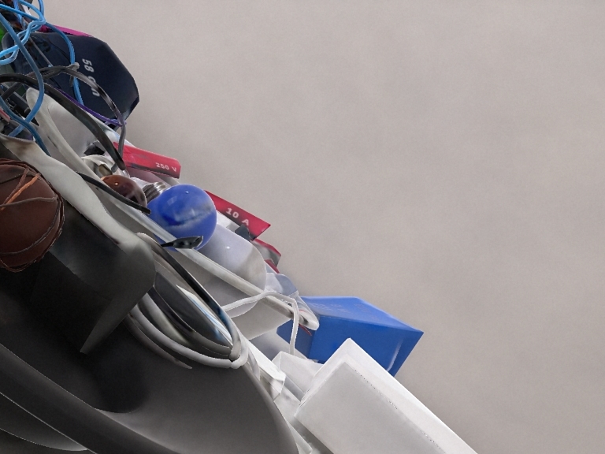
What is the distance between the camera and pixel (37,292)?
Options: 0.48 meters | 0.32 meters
0.32 meters
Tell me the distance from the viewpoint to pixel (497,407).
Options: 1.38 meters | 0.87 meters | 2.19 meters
0.87 meters
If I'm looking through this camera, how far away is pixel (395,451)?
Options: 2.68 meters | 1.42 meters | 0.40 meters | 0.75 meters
0.40 meters
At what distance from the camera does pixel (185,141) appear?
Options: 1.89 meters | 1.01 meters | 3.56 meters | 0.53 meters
1.01 meters
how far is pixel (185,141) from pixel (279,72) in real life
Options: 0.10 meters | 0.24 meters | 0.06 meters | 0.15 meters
0.15 meters
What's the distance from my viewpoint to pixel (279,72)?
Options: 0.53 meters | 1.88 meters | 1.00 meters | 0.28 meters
1.00 meters
